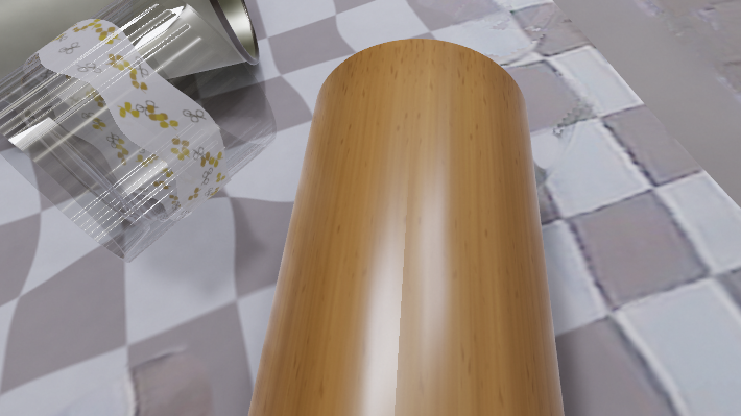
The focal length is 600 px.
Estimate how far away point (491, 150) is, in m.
0.154
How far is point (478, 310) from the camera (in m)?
0.121
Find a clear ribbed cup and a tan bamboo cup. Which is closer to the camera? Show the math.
Clear ribbed cup: pixel (93, 148), depth ≈ 17.2 cm
Tan bamboo cup: pixel (434, 373), depth ≈ 11.0 cm
Comparison: 11.0 < 17.2
Closer to the camera: tan bamboo cup
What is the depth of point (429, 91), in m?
0.160
